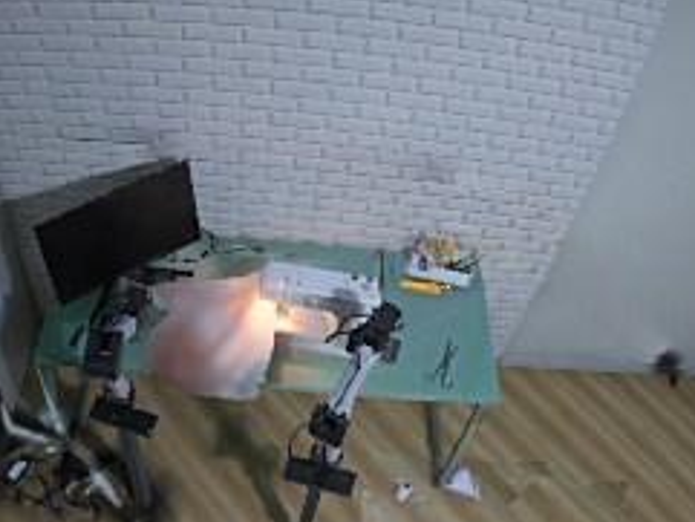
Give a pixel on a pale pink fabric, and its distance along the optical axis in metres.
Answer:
(194, 356), 2.192 metres

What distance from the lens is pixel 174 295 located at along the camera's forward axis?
2325 millimetres

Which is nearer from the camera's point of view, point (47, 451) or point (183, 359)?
point (183, 359)

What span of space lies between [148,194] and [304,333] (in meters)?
0.664

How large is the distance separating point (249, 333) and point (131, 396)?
1.469 feet

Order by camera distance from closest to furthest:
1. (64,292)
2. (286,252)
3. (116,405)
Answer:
(116,405) < (64,292) < (286,252)

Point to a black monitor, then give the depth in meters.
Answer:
(151, 226), 2.231 meters

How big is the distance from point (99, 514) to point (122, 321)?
112.0 centimetres

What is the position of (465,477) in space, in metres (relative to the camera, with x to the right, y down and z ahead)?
(0.495, 0.866, 2.756)

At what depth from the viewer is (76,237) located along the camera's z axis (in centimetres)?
205.2

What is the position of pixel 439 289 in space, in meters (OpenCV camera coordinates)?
(0.331, 0.102, 2.519)

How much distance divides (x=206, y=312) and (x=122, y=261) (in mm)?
324

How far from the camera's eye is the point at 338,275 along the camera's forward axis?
2.162 meters

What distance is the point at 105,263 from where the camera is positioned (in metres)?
2.177

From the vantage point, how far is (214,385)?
2148 mm

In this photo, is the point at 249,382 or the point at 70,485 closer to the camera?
the point at 249,382

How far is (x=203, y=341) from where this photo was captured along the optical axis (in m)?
2.217

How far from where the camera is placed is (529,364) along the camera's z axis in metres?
3.257

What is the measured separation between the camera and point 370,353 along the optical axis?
168.0 cm
